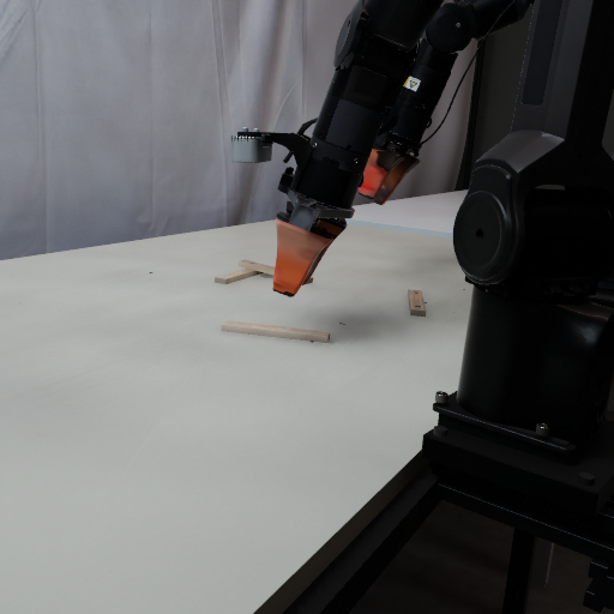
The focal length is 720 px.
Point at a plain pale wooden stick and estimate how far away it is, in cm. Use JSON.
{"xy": [263, 331], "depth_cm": 72.1}
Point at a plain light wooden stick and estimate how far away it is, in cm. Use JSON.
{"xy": [240, 276], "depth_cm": 96.5}
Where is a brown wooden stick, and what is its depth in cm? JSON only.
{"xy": [416, 302], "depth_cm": 87.3}
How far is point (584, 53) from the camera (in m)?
0.41
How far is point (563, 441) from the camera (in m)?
0.44
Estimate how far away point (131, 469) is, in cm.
43.4
